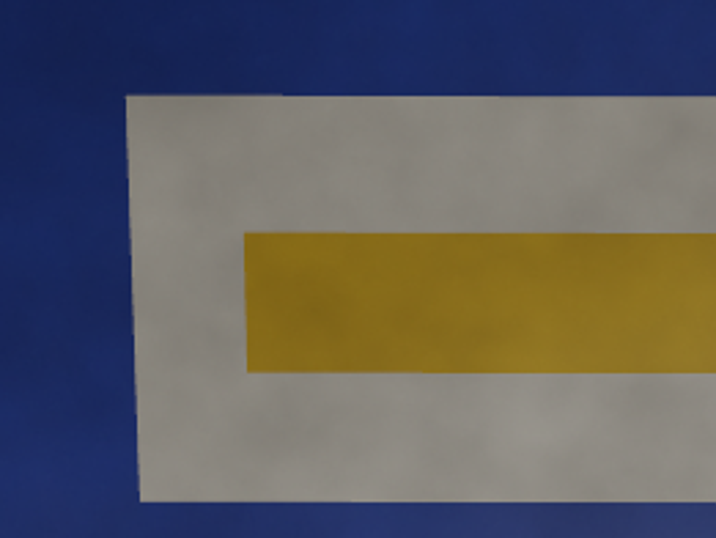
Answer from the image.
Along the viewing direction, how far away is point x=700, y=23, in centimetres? 12.6 cm
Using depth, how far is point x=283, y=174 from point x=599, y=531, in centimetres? 3.0 cm
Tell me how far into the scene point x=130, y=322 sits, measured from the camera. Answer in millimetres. 133 mm
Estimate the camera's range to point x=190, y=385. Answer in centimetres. 13.4 cm
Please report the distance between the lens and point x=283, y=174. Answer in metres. 0.130 m
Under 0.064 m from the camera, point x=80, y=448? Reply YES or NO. NO
